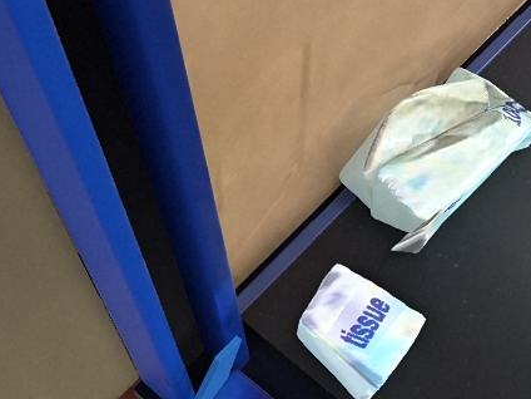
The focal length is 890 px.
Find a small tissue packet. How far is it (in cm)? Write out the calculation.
Position in the image: (385, 330)
Edges: (309, 305), (398, 363)
Apparent size = √((398 - 309)² + (363 - 305)²) = 106 px
Actual size ≈ 6.1 cm
Depth = focal length · actual size / apparent size = 890 · 6.1 / 106 = 51.2 cm
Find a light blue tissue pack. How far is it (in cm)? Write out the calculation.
Position in the image: (400, 166)
Edges: (370, 213), (499, 89)
Apparent size = √((499 - 370)² + (213 - 89)²) = 179 px
Actual size ≈ 11.5 cm
Depth = focal length · actual size / apparent size = 890 · 11.5 / 179 = 57.2 cm
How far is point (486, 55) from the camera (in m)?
0.65
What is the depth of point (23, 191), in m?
0.34
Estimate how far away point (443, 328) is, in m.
0.53
